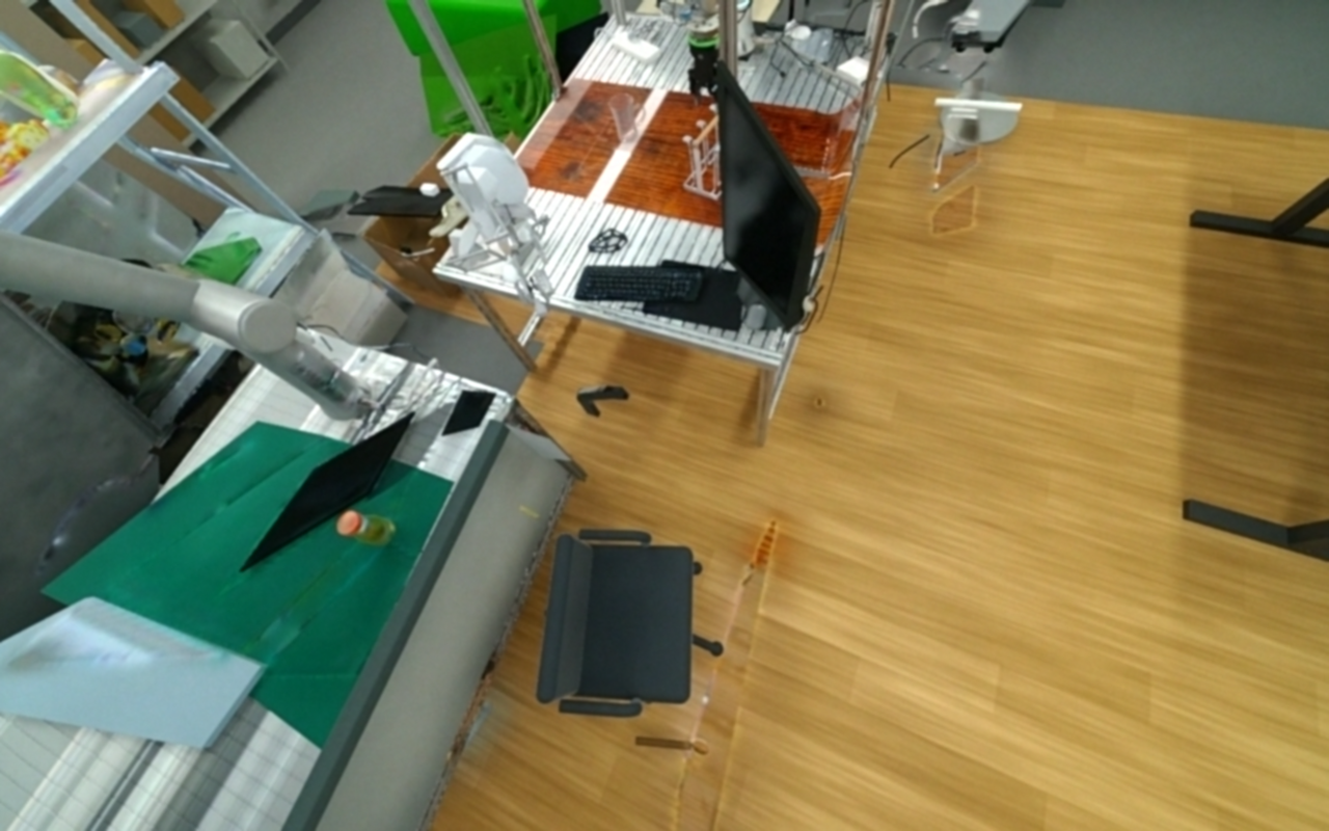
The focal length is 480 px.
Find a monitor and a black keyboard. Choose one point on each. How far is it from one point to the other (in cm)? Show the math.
Monitor: pixel (765, 184), depth ~ 101.6 cm
Black keyboard: pixel (596, 275), depth ~ 149.7 cm
Gap across the image ~ 43.0 cm
Depth gap = 149.7 - 101.6 = 48.1 cm
Total distance = sqrt(gap across the image**2 + depth gap**2) = sqrt(43.0**2 + 48.1**2) = 64.5 cm
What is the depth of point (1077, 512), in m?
1.738
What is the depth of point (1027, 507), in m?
1.768
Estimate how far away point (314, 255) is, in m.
2.082
